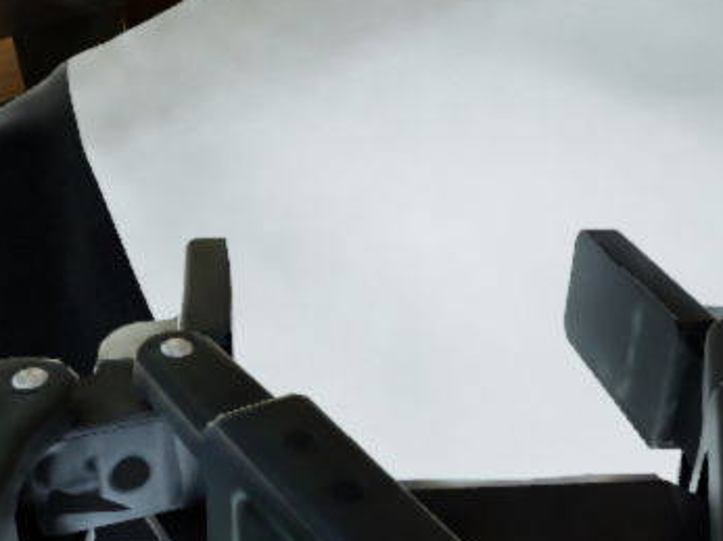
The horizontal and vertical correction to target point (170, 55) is 48 mm to the left and 4 mm up.
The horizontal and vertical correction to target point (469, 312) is 40 mm to the right and 50 mm down.
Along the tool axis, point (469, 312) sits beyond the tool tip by 77 mm.
